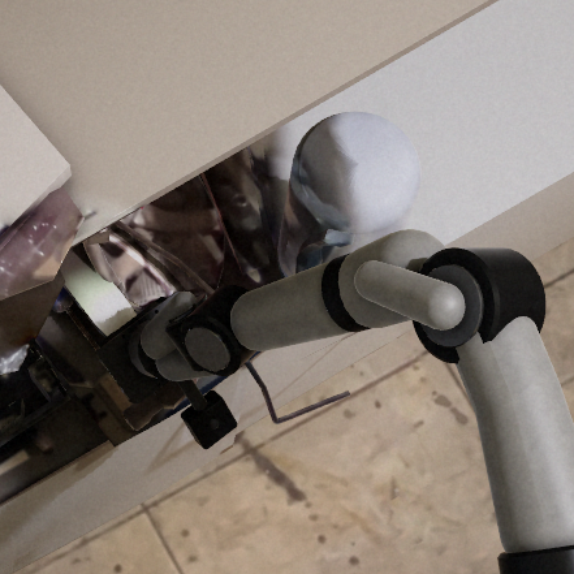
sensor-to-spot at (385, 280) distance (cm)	135
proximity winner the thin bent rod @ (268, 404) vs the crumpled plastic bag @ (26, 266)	crumpled plastic bag
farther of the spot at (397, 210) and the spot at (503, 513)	spot at (397, 210)
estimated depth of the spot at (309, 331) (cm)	145
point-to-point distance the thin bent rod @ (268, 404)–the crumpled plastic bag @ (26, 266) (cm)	53
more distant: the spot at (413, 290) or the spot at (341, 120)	spot at (341, 120)
